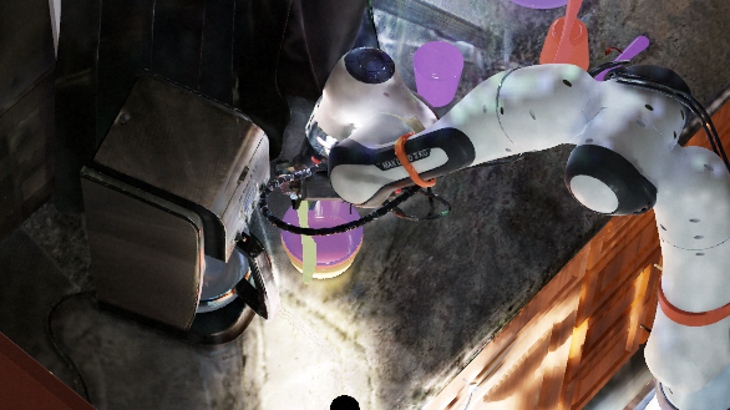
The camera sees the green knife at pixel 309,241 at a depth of 414 centimetres.
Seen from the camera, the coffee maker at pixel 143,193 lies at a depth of 385 centimetres.
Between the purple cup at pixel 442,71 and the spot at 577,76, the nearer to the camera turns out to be the spot at 577,76.
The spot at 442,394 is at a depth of 421 centimetres.
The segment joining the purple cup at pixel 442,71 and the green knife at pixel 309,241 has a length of 40 centimetres.
